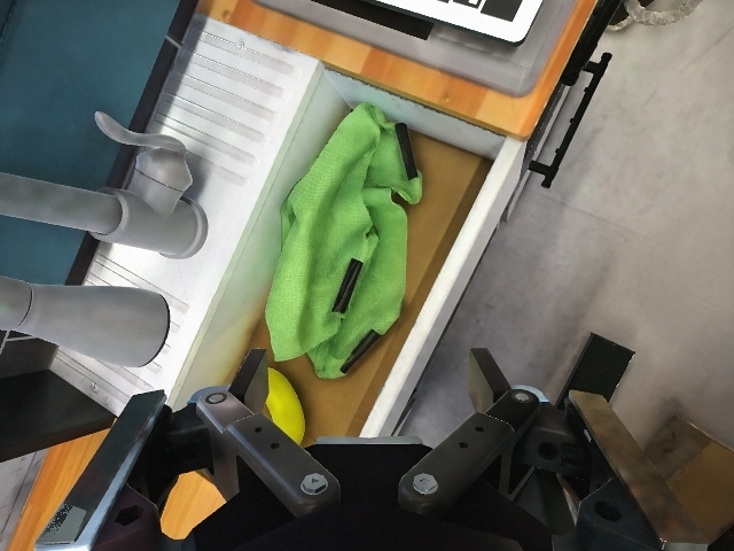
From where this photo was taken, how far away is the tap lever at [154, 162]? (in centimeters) 30.1
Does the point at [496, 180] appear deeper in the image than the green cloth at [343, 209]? No
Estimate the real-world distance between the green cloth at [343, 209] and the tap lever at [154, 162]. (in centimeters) 15.9
